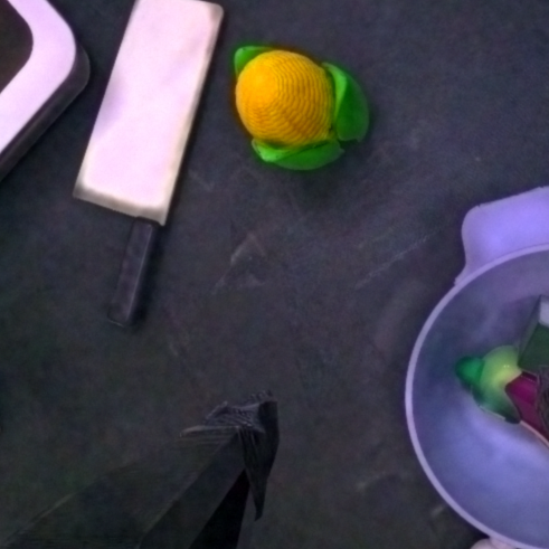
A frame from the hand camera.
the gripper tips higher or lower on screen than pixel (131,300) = lower
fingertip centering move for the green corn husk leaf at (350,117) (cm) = 1.2 to the left, 4.2 up
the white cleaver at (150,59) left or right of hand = left
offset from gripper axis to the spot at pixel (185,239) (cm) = 9.7 to the left, 2.3 down
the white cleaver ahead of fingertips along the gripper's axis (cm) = 20.5
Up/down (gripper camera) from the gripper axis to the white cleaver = up
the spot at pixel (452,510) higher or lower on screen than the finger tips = lower
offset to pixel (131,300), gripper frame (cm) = 12.3 to the left, 4.8 down, 14.4 forward
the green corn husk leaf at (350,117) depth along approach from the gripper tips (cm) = 13.5
